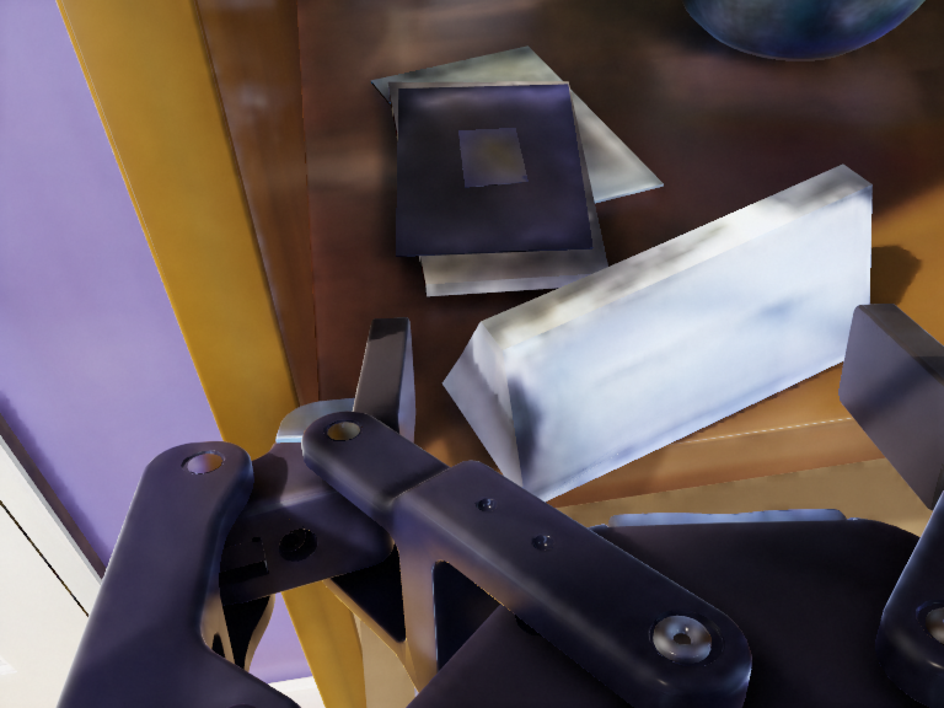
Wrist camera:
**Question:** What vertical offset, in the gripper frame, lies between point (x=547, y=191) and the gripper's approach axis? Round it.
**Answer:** Up 1 cm.

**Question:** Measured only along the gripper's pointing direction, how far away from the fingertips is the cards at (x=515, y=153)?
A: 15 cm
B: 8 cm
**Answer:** B

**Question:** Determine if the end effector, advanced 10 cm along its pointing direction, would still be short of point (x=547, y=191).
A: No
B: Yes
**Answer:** A

